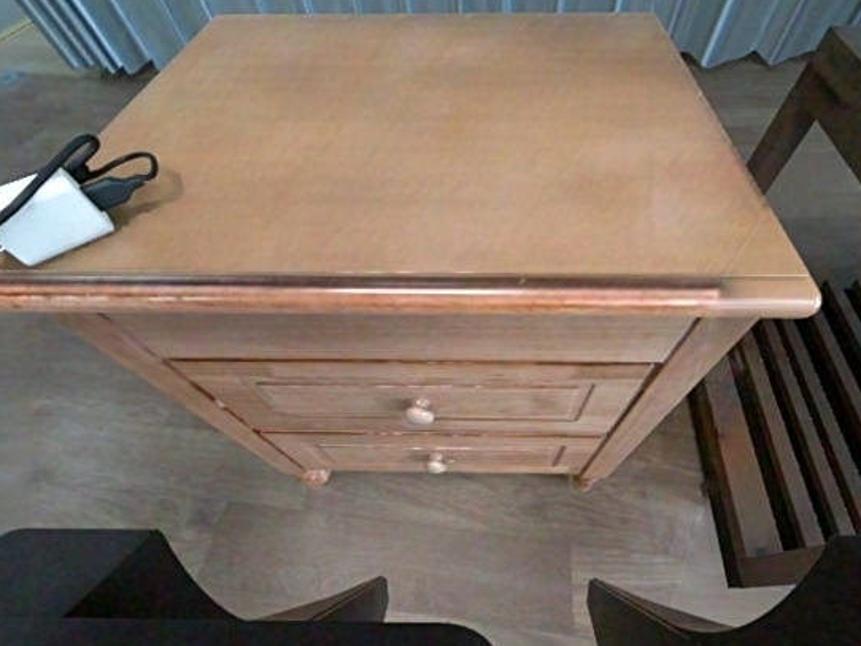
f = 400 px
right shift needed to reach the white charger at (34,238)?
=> No.
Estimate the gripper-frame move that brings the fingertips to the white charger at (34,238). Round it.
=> The hand-frame displacement from the fingertips to the white charger at (34,238) is 26 cm to the left, 11 cm up and 12 cm forward.
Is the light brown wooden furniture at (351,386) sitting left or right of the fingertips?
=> For alignment with the light brown wooden furniture at (351,386), the direction of travel is left.
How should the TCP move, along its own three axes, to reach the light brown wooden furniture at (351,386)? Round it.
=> In the gripper's frame, the offset from the fingertips to the light brown wooden furniture at (351,386) is 12 cm to the left, 3 cm down and 21 cm forward.
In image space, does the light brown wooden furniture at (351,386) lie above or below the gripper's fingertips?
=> The light brown wooden furniture at (351,386) appears above the gripper's fingertips in the photo.
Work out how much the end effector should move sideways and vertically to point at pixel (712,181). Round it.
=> In the wrist camera view, aligning the jaws with pixel (712,181) takes a move of 15 cm to the right and 14 cm up.
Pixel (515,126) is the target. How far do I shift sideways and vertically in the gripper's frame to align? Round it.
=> The alignment correction needed for pixel (515,126) in the gripper's frame is 2 cm to the right and 18 cm up.
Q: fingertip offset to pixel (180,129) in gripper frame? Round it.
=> From the current fingertip position, pixel (180,129) is reached by moving 24 cm to the left, 18 cm up and 25 cm forward.
